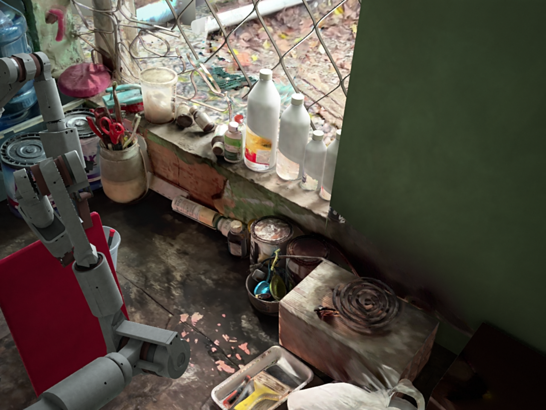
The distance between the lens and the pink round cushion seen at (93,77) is 1.93 m.
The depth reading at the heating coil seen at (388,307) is 1.36 m.
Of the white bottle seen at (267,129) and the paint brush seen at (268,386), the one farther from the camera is the white bottle.
